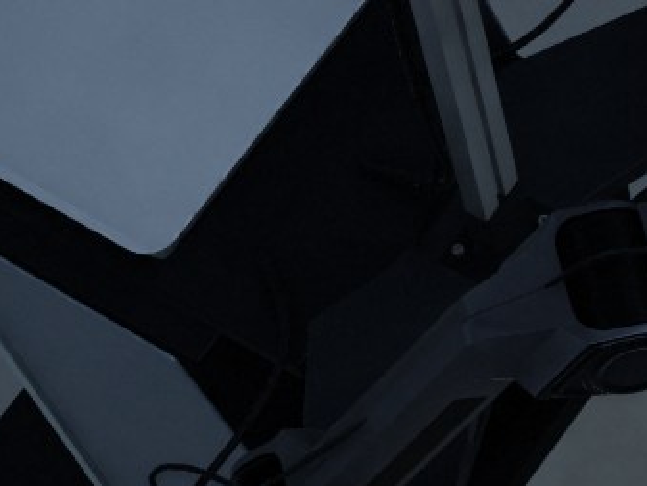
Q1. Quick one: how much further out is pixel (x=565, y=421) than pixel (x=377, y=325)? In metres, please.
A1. 0.3

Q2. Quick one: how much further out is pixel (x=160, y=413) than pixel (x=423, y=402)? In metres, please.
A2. 0.5

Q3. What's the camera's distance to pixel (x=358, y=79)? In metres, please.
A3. 2.0

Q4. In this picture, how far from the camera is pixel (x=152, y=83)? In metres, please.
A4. 2.0

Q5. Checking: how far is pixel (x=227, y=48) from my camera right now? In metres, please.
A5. 2.0

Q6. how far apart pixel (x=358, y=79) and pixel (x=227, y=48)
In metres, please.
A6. 0.1

